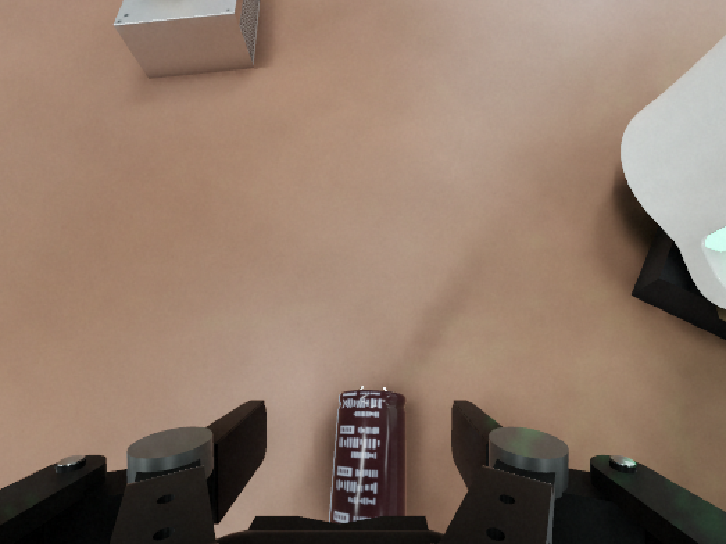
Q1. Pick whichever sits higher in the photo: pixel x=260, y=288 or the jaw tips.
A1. Pixel x=260, y=288 is higher in the photo.

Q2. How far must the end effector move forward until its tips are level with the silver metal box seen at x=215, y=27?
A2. 13.2 cm or so.

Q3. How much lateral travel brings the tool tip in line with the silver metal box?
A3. Just about 12.3 cm left.

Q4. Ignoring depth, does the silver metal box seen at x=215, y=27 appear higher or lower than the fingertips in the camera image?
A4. The silver metal box seen at x=215, y=27 is higher in the camera image.

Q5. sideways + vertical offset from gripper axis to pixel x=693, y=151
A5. Move the gripper 15.5 cm right and 11.9 cm up.

